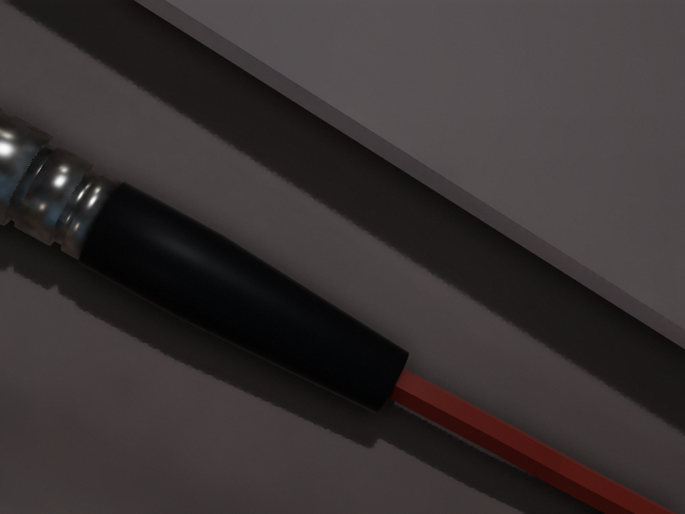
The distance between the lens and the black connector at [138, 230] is 34.5 centimetres.
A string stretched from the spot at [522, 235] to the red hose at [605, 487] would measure 5.9 centimetres.
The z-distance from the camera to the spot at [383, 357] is 35.0 centimetres.
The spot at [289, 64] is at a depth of 35.1 centimetres.
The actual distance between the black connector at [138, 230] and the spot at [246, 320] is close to 3.1 centimetres.
